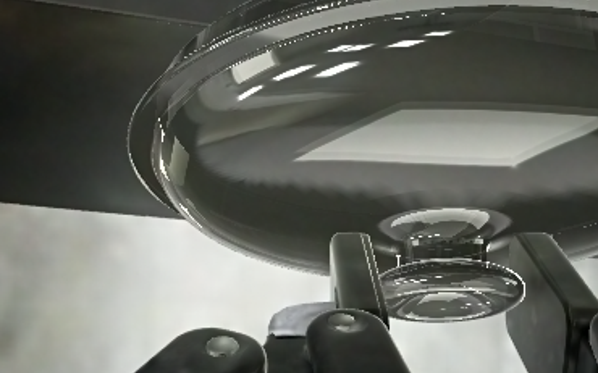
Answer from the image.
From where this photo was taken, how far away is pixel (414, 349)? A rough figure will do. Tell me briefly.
I'd estimate 12in.
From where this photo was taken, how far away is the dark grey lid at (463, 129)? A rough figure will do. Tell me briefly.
I'd estimate 5in.
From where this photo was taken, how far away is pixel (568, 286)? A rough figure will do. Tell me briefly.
I'd estimate 6in.
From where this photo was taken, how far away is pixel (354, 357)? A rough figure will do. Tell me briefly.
I'd estimate 5in.
